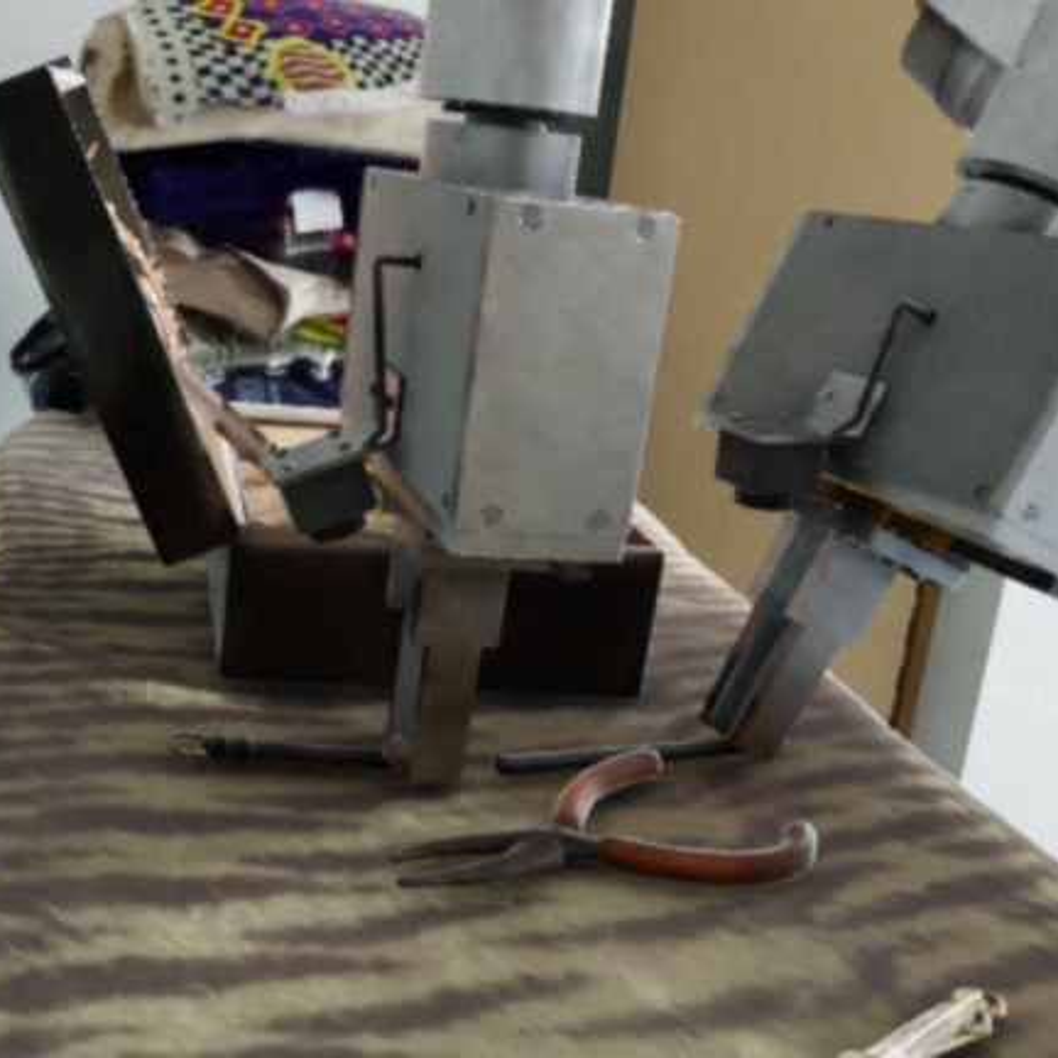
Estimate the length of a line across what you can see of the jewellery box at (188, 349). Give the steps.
Real size ≈ 23.2 cm
Edge pixels: (58, 59), (338, 683)
Size in pixels = √((338 − 58)² + (683 − 59)²) = 684 px
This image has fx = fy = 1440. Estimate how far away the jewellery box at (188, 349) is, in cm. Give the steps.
Distance from the camera = focal length × real size ÷ size in pixels = 1440 × 23.2 ÷ 684 = 48.8 cm
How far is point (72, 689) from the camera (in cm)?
45.9
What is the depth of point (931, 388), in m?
0.412
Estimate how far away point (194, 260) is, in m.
0.823
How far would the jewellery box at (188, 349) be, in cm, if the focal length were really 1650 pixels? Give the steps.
Distance from the camera = focal length × real size ÷ size in pixels = 1650 × 23.2 ÷ 684 = 56.0 cm
